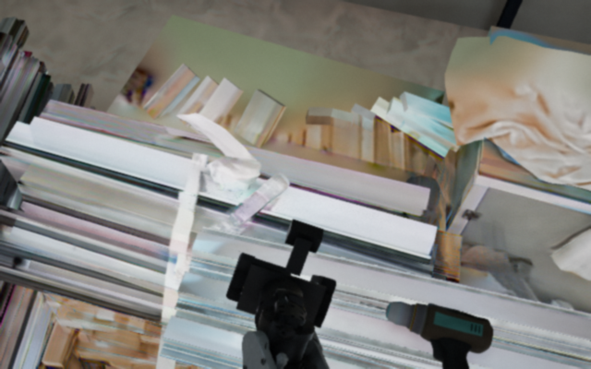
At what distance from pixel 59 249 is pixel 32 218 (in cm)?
9.5

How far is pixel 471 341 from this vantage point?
1.005 metres

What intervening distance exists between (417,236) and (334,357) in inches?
13.54

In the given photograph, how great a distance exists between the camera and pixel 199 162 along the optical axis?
134.0 centimetres

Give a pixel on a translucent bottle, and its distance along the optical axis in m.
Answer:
(273, 190), 1.276 m

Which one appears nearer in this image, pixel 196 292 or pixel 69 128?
pixel 196 292

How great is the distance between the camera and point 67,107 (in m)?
1.508

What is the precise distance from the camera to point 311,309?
0.808 m

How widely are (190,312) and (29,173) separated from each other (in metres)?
0.512

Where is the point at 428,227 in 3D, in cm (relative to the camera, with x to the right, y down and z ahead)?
(27.5, 8.9, 128.6)

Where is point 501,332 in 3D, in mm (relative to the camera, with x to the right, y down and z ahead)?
(359, 258, 1079)

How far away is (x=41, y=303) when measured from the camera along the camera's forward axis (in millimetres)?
1824

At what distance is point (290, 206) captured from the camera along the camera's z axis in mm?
1301

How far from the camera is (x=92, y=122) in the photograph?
1.488 metres

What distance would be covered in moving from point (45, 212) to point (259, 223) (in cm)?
45.5

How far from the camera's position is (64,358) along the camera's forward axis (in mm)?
1629

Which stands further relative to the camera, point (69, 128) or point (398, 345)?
point (69, 128)

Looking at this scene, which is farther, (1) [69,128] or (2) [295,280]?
(1) [69,128]
